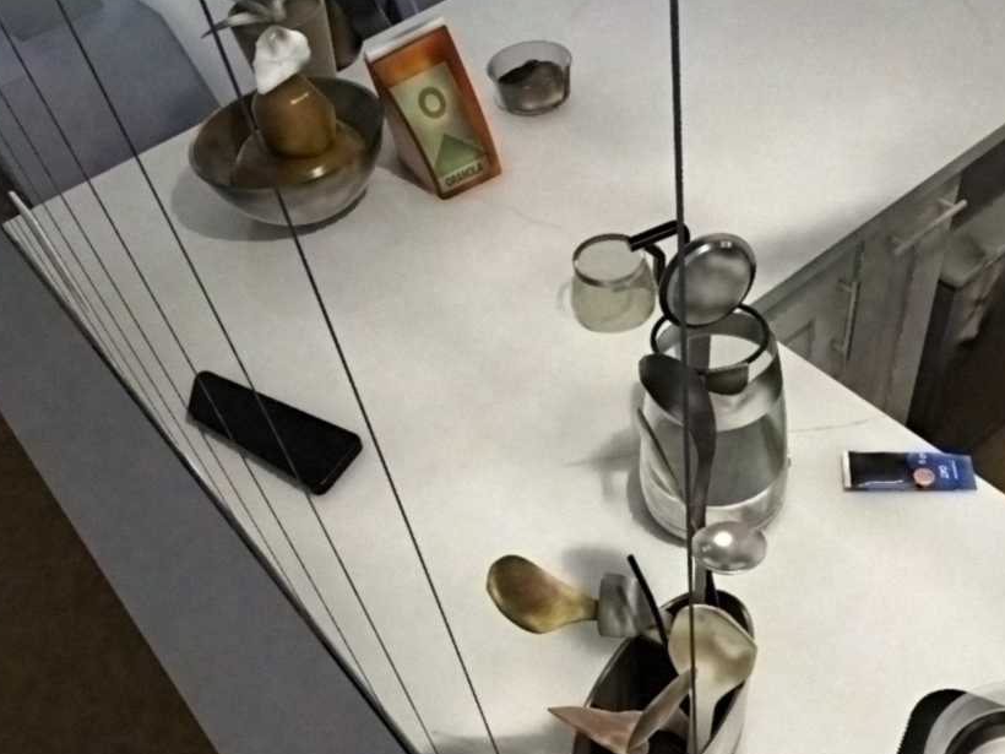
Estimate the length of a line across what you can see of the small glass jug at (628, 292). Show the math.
Real size ≈ 11.7 cm
Opposite edges: (617, 234), (636, 327)
Size in the image = √((636 − 617)² + (327 − 234)²) = 95 px
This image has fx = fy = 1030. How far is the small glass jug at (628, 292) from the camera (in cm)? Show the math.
Depth = focal length × real size ÷ size in the image = 1030 × 11.7 ÷ 95 = 126.9 cm
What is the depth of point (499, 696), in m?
1.005
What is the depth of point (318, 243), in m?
1.472
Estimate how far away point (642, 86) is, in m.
1.625
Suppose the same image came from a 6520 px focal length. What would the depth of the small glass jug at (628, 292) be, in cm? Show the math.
Depth = focal length × real size ÷ size in the image = 6520 × 11.7 ÷ 95 = 803.0 cm
